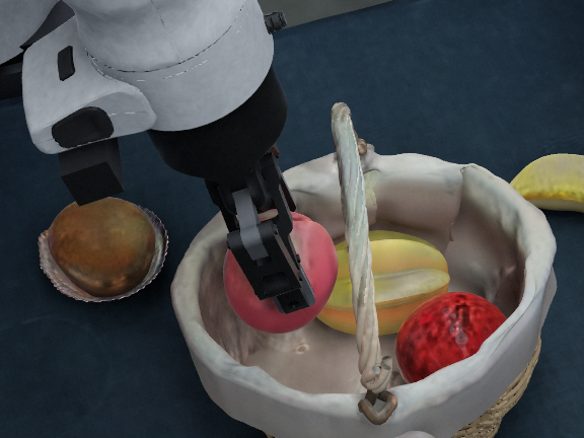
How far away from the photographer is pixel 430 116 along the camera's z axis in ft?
4.458

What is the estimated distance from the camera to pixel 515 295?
1.157 m

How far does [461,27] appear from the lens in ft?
4.635

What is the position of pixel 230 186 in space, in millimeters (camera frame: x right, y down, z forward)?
(-32, -17, 973)

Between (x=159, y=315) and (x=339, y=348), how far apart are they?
0.135 meters

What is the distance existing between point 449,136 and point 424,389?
0.326m

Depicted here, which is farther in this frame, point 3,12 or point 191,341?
point 3,12

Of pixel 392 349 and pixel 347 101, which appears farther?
pixel 347 101

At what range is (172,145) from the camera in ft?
3.131

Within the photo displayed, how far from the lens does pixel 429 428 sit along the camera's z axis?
42.40 inches

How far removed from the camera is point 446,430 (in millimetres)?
1088

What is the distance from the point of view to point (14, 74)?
142.1 cm

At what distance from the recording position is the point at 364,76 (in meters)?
1.388

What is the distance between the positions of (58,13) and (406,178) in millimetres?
390

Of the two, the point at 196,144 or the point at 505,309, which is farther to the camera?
the point at 505,309

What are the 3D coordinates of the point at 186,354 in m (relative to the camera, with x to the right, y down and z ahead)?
(-0.071, 0.091, 1.241)

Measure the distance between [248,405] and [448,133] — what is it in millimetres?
339

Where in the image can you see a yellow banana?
[564, 175]
